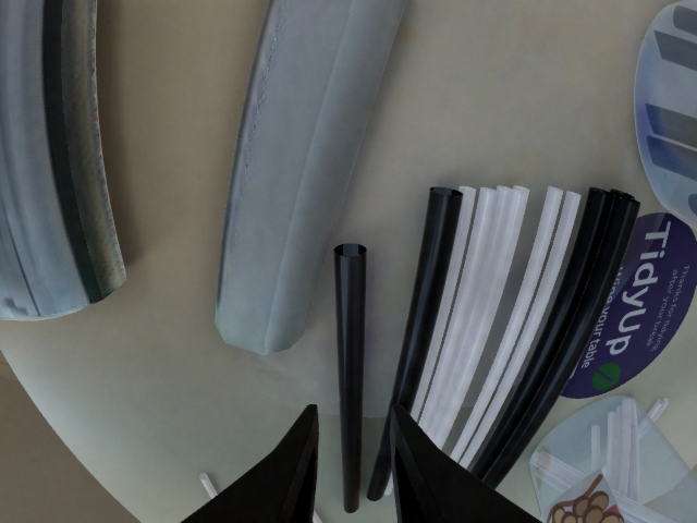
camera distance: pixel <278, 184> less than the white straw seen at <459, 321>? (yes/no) Yes
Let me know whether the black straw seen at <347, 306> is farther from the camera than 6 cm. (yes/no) Yes
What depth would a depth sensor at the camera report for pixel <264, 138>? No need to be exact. 9 cm
